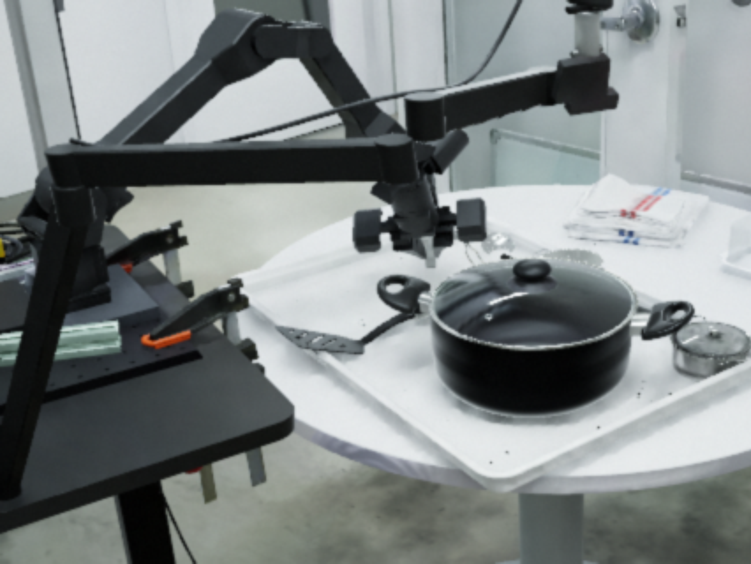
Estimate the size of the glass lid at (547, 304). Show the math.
Real span ≈ 24.5 cm
Edge pixels: (428, 304), (637, 304)
Span in the image = 637 - 428 = 209 px
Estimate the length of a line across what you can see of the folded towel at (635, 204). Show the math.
Real span ≈ 16.8 cm
Edge pixels: (578, 198), (682, 209)
Span in the image = sqrt((682 - 578)^2 + (209 - 198)^2) = 105 px
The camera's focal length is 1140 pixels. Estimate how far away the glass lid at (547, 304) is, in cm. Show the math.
Distance from the camera = focal length * real span / span in the image = 1140 * 24.5 / 209 = 133.6 cm
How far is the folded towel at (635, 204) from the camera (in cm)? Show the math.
Distance from the camera = focal length * real span / span in the image = 1140 * 16.8 / 105 = 182.4 cm
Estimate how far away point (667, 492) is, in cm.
238.4
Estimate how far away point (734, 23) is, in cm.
229.7
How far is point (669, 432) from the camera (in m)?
1.286
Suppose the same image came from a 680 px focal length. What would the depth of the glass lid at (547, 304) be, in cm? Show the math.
Distance from the camera = focal length * real span / span in the image = 680 * 24.5 / 209 = 79.7 cm
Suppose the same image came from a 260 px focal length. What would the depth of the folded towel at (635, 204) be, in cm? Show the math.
Distance from the camera = focal length * real span / span in the image = 260 * 16.8 / 105 = 41.6 cm
